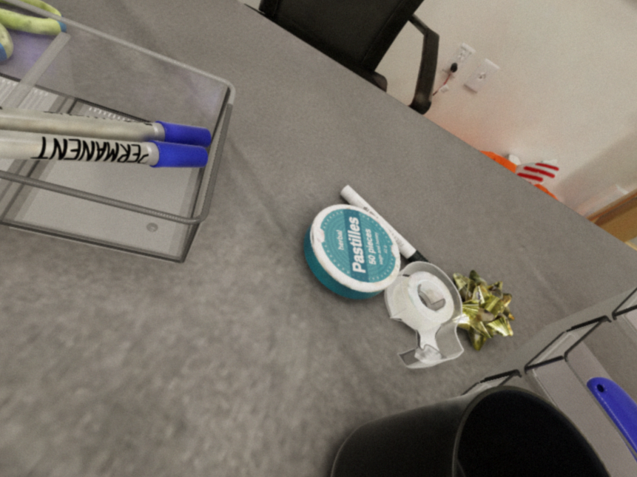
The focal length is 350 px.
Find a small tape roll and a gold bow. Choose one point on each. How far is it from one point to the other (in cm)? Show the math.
Small tape roll: pixel (422, 276), depth ≈ 27.5 cm
Gold bow: pixel (476, 306), depth ≈ 27.3 cm
Difference in the image plane ≈ 4.9 cm
Depth difference = 27.5 - 27.3 = 0.2 cm
Distance = √(difference in the image plane² + depth difference²) = √(4.9² + 0.2²) = 4.9 cm
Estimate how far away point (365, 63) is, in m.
1.038
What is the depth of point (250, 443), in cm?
19.1
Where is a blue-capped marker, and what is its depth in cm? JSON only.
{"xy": [76, 147], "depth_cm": 18.4}
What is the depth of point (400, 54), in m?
1.466
